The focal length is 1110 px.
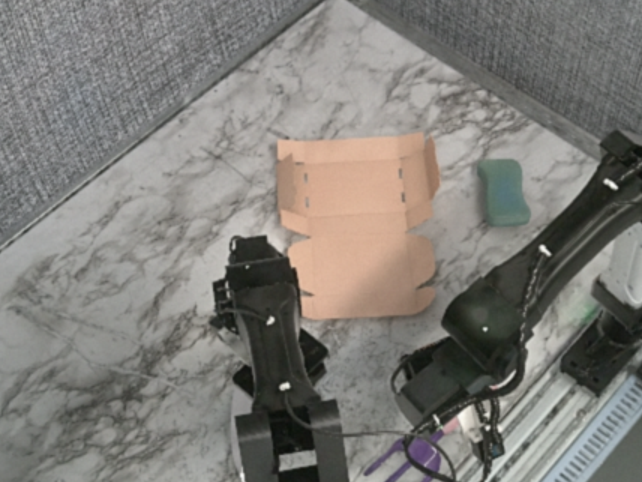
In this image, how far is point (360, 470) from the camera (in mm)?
1419

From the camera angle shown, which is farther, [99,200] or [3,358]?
[99,200]

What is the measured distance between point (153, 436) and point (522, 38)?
844 mm

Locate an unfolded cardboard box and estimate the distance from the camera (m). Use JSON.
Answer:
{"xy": [344, 212], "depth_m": 1.649}

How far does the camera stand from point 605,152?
1.120 m

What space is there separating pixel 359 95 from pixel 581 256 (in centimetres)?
75.6

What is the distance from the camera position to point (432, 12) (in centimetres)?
187.8

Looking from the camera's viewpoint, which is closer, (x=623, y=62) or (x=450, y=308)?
(x=450, y=308)

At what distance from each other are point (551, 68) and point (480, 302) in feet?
2.514

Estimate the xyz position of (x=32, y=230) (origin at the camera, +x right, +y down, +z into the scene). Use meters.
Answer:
(-0.425, -0.015, 1.647)

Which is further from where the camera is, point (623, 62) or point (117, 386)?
point (623, 62)

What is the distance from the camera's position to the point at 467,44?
1867 millimetres

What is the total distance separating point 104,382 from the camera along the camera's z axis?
1501 mm

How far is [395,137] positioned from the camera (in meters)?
1.715

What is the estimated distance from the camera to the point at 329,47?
1.843 meters

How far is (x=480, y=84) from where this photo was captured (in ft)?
5.941

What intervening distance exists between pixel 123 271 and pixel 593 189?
2.466 ft

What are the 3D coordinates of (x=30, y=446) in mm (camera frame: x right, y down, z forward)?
(-379, 268, 1450)
